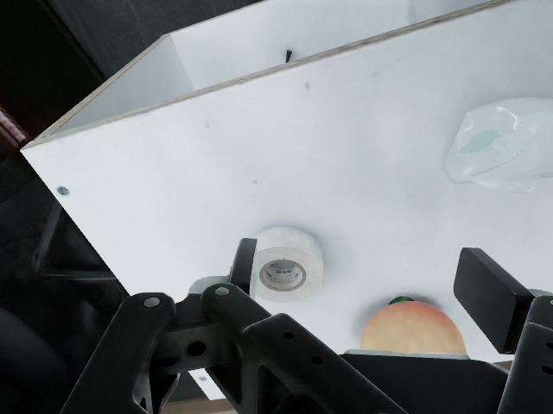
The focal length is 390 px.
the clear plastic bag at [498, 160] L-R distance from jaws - right 3.3 in
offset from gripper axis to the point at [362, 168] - right 0.7 in, then up 0.7 in
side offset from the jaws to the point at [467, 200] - right 3.3 in
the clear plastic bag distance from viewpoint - 8.0 in
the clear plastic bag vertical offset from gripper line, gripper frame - up 1.1 in
